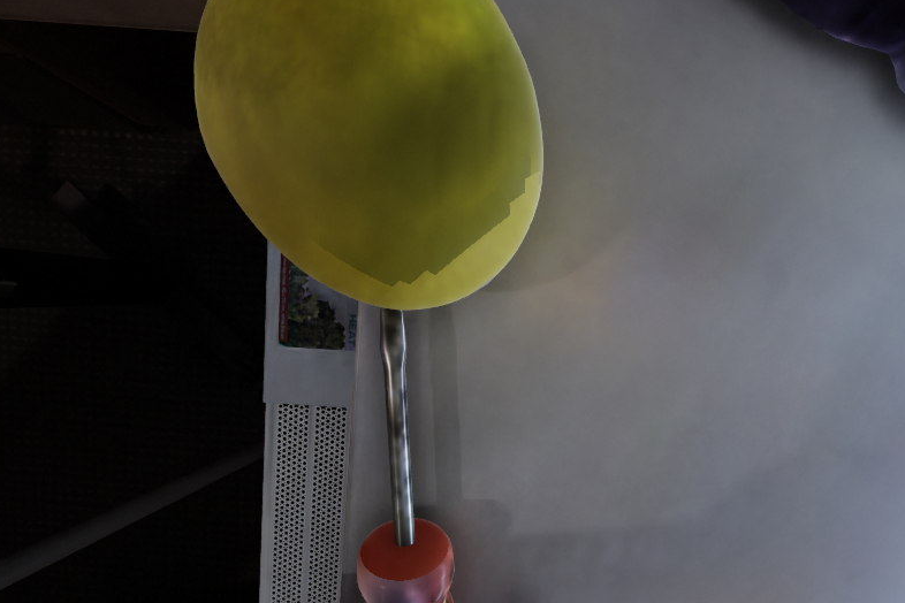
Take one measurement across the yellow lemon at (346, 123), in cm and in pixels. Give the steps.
Real size ≈ 5.6 cm
Opposite edges: (235, 198), (505, 18)
Size in pixels = √((505 - 235)² + (198 - 18)²) = 324 px
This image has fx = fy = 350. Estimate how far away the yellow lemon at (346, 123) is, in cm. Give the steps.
Depth = focal length × real size / size in pixels = 350 × 5.6 / 324 = 6.0 cm
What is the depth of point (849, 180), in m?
0.111
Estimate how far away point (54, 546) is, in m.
0.457
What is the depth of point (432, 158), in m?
0.053
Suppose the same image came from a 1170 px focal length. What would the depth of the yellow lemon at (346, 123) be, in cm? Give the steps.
Depth = focal length × real size / size in pixels = 1170 × 5.6 / 324 = 20.2 cm
